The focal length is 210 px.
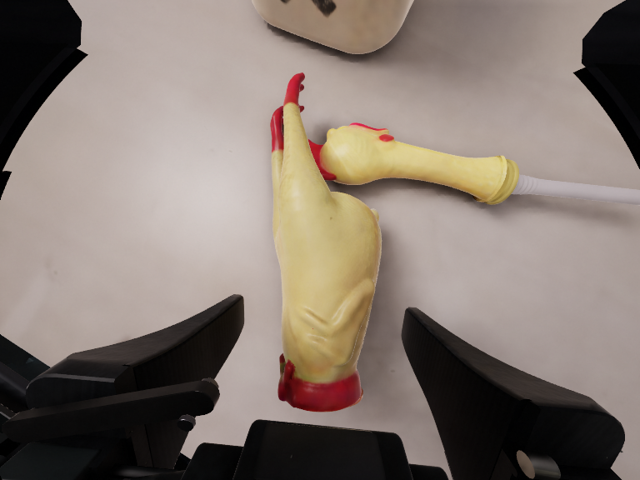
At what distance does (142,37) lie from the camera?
0.710 ft

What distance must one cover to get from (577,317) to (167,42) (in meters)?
0.460

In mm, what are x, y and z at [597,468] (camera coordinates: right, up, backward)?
(69, -57, -51)

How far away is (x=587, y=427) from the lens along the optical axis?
1.89 inches

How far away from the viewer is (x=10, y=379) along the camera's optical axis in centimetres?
16.1

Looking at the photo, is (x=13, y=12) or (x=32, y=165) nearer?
(x=13, y=12)

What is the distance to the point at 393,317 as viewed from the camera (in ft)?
0.571

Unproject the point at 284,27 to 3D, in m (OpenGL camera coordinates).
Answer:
(-0.034, 0.204, -0.198)

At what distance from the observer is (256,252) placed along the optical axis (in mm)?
185

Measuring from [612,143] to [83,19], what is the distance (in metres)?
0.540

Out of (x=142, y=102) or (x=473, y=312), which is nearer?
(x=473, y=312)

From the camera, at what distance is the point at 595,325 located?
168 mm

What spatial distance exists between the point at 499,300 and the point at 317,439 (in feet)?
0.690

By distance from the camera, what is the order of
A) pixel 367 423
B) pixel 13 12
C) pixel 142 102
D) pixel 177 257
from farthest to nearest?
1. pixel 142 102
2. pixel 177 257
3. pixel 367 423
4. pixel 13 12

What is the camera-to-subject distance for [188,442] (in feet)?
0.551

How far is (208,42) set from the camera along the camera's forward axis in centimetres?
21.3

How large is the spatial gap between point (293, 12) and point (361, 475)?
0.277 m

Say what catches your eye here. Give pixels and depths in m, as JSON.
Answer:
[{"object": "headless yellow rubber chicken", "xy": [334, 318], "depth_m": 0.106}]
